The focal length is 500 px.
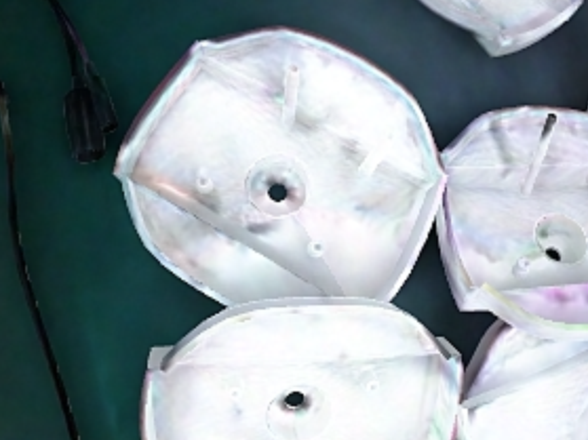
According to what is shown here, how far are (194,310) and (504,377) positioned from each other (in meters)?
0.122

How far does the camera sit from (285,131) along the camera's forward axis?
0.195m

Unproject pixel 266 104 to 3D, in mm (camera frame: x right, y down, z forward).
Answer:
(-10, -46, 196)

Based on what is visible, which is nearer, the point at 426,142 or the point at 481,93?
the point at 426,142

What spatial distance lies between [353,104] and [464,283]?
3.02 inches

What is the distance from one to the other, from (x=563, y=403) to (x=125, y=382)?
0.553 feet

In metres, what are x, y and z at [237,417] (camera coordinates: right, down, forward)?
(-0.019, 0.071, 0.168)

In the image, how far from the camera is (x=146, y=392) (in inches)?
5.61

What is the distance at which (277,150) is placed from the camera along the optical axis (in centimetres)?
19.3

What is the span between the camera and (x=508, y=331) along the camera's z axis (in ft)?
0.555

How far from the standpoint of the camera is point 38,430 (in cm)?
17.9

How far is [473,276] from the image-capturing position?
18.0cm

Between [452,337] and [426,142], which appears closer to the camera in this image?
[426,142]

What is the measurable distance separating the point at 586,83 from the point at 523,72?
0.040 m

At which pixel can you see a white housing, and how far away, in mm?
(580,186), 203 mm

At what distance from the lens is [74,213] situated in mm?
197

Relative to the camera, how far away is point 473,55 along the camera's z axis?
22.3 cm

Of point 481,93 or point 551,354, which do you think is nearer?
point 551,354
